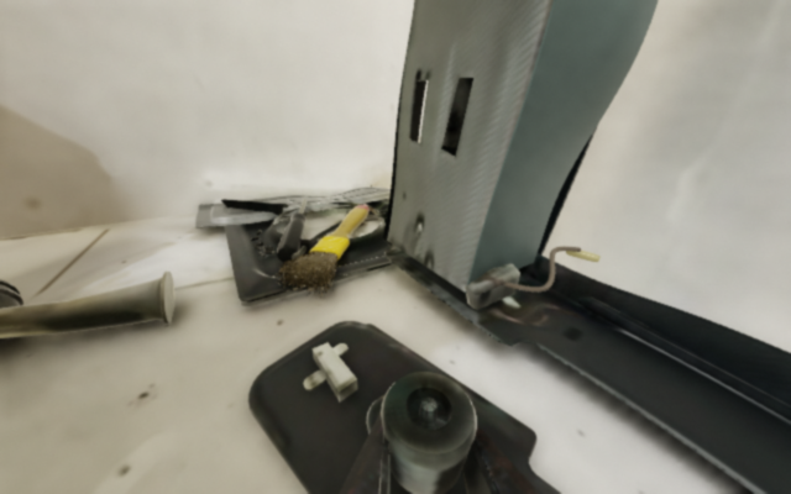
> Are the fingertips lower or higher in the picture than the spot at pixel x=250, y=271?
lower
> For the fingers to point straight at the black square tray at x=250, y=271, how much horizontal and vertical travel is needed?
left: 124mm, then up: 9mm
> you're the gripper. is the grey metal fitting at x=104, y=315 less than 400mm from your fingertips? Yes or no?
yes
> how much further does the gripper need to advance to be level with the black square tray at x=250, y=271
156mm
